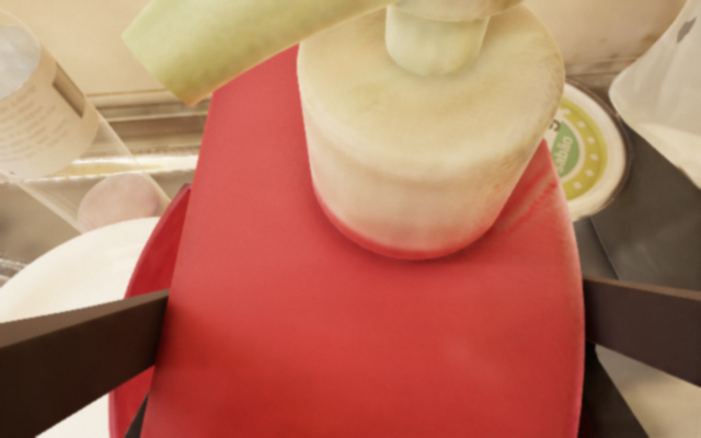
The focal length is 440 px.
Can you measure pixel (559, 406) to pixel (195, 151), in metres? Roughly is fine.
~0.38 metres
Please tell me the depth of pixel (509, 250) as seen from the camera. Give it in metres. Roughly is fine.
~0.07 metres
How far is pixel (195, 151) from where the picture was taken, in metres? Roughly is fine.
~0.39 metres
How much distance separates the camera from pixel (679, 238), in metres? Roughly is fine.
~0.28 metres
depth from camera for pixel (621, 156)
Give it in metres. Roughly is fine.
~0.30 metres
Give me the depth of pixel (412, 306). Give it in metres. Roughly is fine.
~0.07 metres
